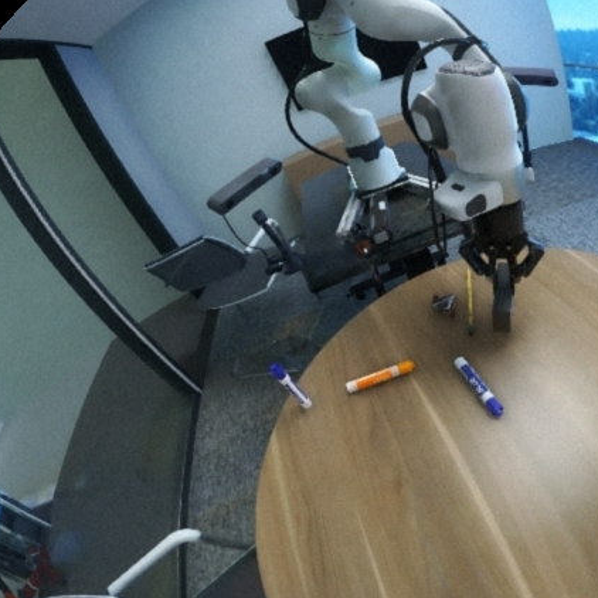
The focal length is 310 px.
direct distance the white board eraser located at (503, 305)–the spot at pixel (547, 516): 31.3 centimetres
direct distance the spot at pixel (203, 502)–the spot at pixel (78, 262): 134.8 centimetres
direct distance the spot at pixel (536, 540)–the spot at pixel (566, 451): 12.6 centimetres
direct distance the spot at pixel (454, 376)–the spot at pixel (357, 295): 138.5 centimetres
